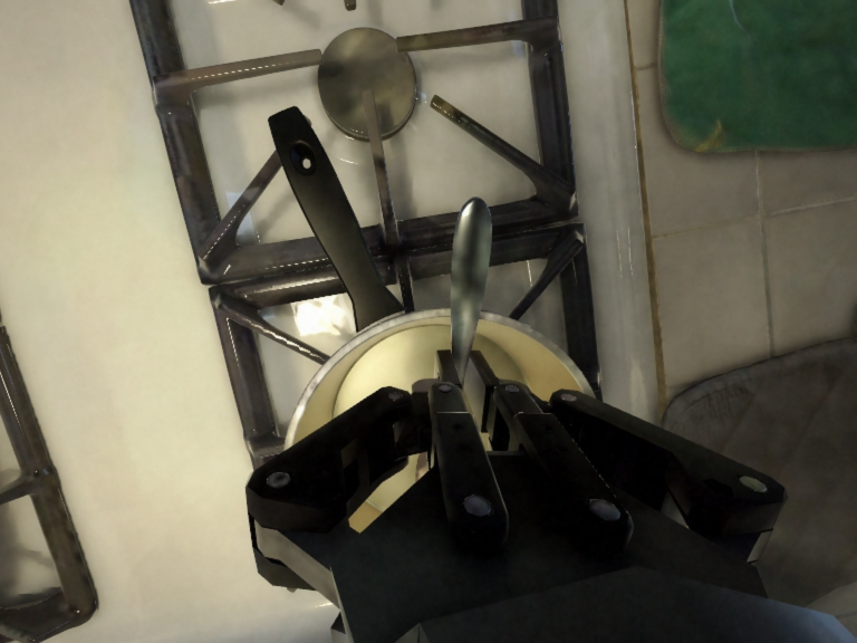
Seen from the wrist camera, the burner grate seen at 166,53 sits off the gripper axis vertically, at 6.5 inches up.
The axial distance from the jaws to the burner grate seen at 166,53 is 4.2 inches.
